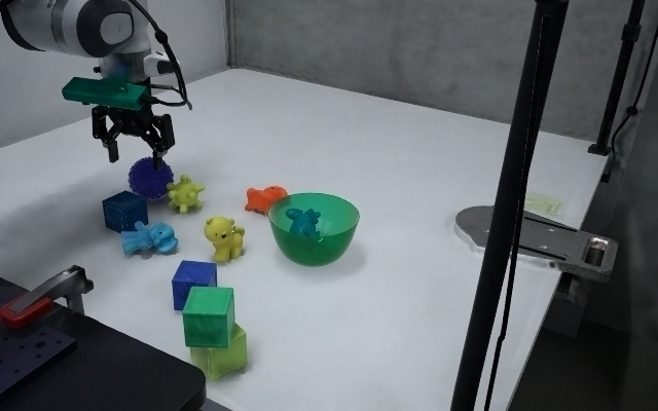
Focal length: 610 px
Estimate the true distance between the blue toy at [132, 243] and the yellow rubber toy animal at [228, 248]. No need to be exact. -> Estimated: 16 centimetres.
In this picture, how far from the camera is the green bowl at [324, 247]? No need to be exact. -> It's about 95 centimetres away.
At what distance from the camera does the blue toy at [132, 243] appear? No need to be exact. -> Around 101 centimetres.
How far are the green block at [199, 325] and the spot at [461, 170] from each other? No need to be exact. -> They're about 83 centimetres apart.
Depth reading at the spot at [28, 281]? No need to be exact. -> It's 95 centimetres away.
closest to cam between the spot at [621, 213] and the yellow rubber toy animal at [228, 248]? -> The closer one is the yellow rubber toy animal at [228, 248].
